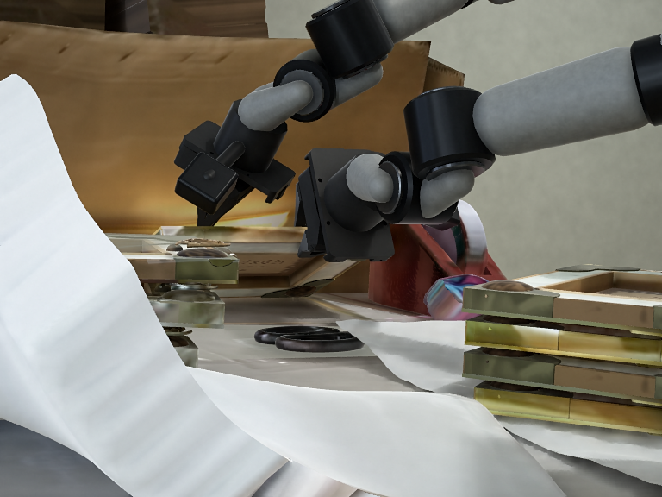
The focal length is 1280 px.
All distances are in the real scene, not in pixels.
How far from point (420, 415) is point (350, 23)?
510 mm

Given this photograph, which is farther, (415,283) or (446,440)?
(415,283)

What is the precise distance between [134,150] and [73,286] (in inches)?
35.91

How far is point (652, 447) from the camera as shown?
2.412 feet

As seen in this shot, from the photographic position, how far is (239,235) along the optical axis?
1146mm

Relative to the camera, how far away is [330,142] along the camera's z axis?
4.547 feet

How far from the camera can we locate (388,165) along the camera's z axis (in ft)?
3.328

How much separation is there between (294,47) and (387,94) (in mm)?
114

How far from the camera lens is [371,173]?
1.020 metres

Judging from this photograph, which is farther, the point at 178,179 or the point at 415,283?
the point at 415,283

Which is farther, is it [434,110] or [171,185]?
[171,185]

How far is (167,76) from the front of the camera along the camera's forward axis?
1322 mm

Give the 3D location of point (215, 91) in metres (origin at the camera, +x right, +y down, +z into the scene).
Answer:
(-0.121, -0.165, 1.344)

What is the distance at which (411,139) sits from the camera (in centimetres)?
98.1

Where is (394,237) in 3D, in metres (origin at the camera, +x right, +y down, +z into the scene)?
(0.065, -0.011, 1.324)

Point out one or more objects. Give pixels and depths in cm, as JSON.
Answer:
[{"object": "scissors", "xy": [306, 335], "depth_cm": 104.8}]

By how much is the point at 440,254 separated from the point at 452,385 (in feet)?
1.318

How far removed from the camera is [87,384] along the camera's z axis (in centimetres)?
45.9
